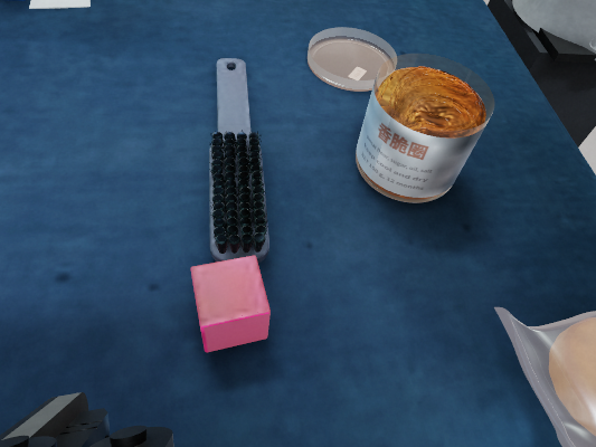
The additional distance from the camera to the clear snack tub seen at <421, 126>, beyond the pink cube seen at <225, 325>, is 43 mm.
The spot at <259, 332> has a depth from the camera of 252 mm.
The distance of the clear snack tub seen at <421, 126> from the pink cube seen at <225, 325> is about 164 mm.
